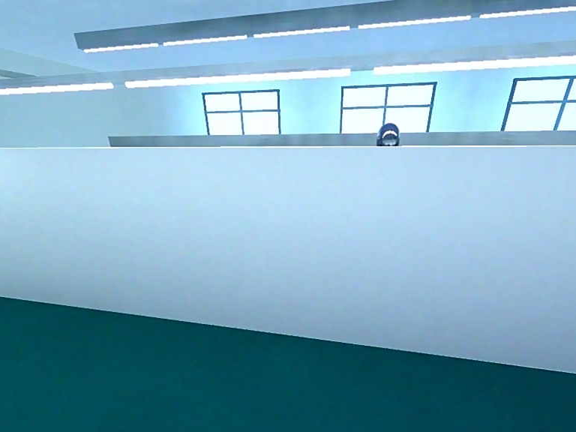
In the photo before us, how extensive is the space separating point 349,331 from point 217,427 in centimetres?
49.9

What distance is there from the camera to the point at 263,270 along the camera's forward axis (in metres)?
0.87

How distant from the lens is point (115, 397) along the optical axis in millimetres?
755

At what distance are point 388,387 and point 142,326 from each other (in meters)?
0.98

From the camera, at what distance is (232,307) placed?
962 millimetres

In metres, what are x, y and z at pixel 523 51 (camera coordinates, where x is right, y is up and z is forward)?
(0.926, 0.643, 0.883)

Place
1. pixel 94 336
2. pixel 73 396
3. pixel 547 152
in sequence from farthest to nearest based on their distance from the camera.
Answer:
1. pixel 94 336
2. pixel 73 396
3. pixel 547 152

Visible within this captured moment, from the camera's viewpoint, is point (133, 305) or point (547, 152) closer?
point (547, 152)

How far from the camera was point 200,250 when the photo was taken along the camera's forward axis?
0.90 m

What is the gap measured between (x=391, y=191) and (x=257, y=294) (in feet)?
1.99

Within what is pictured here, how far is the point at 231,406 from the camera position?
71.1 centimetres

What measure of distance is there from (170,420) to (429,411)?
0.74 m

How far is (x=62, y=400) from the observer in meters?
0.76

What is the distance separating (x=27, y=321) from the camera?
109.0cm

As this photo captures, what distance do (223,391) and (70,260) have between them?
2.882ft

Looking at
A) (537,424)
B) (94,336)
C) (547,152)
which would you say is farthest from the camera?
(94,336)

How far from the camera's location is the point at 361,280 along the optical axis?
793 millimetres

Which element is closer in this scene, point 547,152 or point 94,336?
point 547,152

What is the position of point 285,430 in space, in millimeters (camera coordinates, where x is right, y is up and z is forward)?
(-4, -584, 643)

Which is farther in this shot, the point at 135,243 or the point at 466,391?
the point at 135,243

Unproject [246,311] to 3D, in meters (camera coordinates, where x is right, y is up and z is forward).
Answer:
(-0.161, -0.382, 0.952)

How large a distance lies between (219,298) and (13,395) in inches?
25.77

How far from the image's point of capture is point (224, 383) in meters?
0.78
